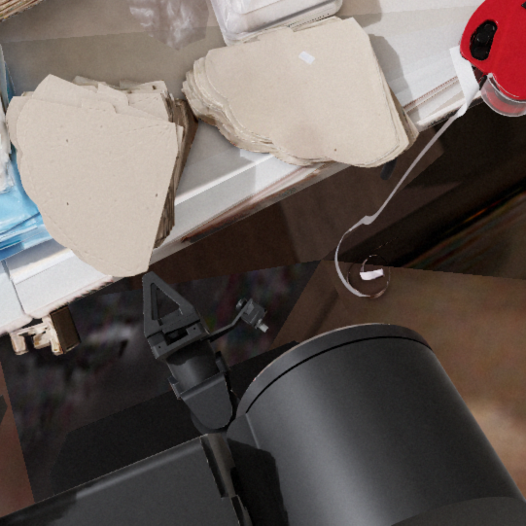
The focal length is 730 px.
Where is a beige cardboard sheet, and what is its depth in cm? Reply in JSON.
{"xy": [104, 174], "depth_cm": 95.5}
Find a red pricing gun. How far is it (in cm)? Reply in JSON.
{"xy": [523, 45], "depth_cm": 98.6}
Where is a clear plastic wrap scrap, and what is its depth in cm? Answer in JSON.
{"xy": [185, 7], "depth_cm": 110.5}
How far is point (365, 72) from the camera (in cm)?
100.8
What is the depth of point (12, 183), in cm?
97.7
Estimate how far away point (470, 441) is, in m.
0.34
